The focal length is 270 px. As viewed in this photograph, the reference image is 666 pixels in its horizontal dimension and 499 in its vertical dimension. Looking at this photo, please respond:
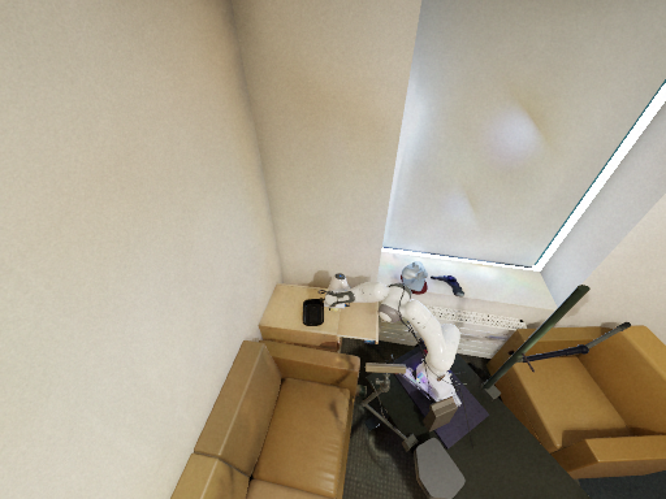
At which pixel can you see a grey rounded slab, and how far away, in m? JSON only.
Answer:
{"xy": [431, 467], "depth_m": 1.248}

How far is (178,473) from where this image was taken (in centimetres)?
120.9

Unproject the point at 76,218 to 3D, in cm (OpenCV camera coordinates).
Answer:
(-62.6, -7.4, 66.4)

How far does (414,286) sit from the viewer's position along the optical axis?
2.05m

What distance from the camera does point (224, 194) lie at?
128.7cm

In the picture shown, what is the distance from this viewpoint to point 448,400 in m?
1.29

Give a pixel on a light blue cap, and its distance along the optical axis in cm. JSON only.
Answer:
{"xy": [416, 282], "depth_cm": 206.3}

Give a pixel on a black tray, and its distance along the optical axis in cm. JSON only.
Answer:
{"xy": [314, 316], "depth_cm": 196.3}

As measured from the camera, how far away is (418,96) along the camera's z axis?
1.59 meters

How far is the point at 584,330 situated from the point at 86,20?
2.93 m

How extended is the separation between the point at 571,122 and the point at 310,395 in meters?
2.28

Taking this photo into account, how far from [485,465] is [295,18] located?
2.23 metres

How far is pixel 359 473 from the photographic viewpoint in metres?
1.88

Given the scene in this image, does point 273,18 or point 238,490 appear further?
point 238,490

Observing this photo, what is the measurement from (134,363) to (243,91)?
1.25 meters

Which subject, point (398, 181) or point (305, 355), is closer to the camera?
point (305, 355)

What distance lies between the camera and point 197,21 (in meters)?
0.98

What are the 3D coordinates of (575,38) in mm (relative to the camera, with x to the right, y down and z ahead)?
(1156, -1007, 1299)

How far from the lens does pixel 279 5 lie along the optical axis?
44.77 inches

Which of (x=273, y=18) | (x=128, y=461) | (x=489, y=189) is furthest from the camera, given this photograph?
(x=489, y=189)
